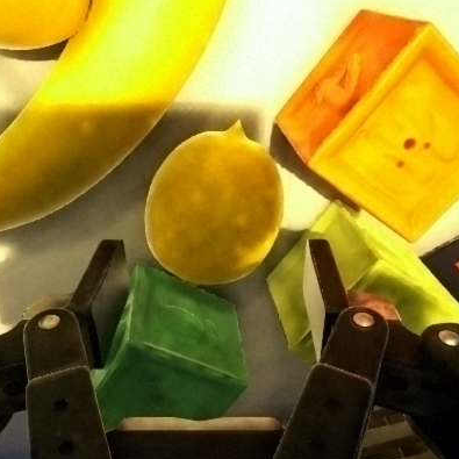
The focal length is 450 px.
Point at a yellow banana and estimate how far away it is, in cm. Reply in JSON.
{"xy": [170, 16], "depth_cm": 13.1}
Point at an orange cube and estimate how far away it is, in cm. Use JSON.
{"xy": [415, 145], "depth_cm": 14.6}
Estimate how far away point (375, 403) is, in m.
0.109
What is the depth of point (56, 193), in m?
0.161
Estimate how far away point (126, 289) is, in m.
0.149
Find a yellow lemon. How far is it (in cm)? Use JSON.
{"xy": [234, 178], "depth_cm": 14.9}
